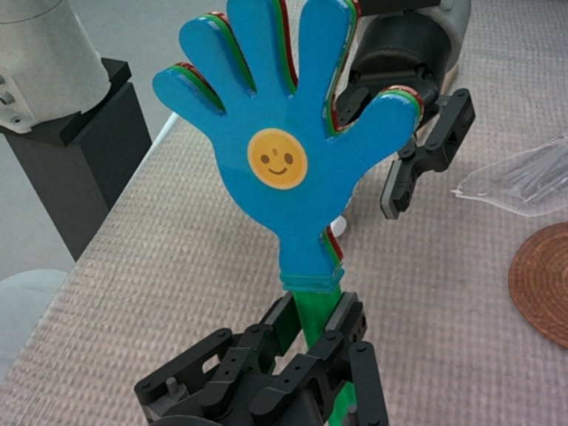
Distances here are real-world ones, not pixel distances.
Query: How far is the spot at pixel (310, 318) from the spot at pixel (308, 67)?
Result: ~14.7 centimetres.
Query: Would the spot at pixel (356, 301) be more than 71 centimetres from the camera in this shot? True or false?
Result: False.
Query: What's the distance from my viewpoint to the spot at pixel (401, 146)?
Result: ~26.4 centimetres.
